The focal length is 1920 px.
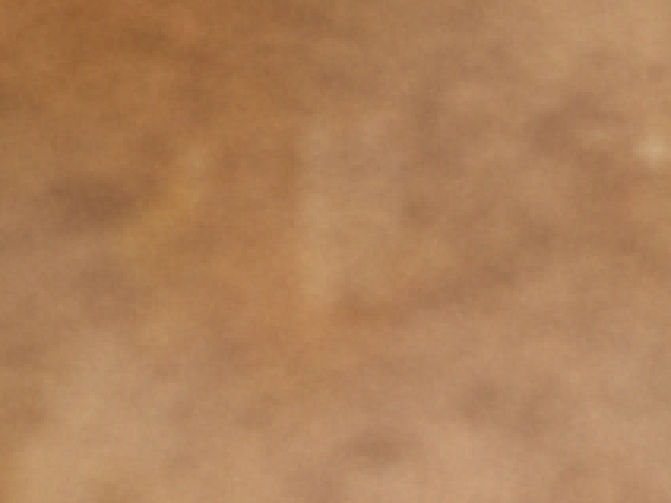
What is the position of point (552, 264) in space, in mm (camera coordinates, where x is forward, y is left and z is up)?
(691, -78, -5)

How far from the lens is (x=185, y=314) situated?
68.6 cm

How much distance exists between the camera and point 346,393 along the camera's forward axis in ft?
2.18

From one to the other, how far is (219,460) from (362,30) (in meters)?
0.20

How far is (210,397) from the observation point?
666 mm

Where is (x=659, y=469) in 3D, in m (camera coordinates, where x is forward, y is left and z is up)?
(0.641, -0.108, -0.073)

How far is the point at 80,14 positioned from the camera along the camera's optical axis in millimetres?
772

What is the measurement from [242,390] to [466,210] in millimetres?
110

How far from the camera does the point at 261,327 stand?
2.235ft

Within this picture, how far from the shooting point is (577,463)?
0.64m

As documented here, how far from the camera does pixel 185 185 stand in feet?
2.36

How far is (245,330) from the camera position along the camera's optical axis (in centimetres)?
68.1

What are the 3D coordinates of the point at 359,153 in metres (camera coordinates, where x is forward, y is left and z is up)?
(0.724, -0.009, 0.037)

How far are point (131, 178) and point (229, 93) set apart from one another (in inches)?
2.12

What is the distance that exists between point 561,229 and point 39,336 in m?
0.19

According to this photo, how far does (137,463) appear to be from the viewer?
652 millimetres
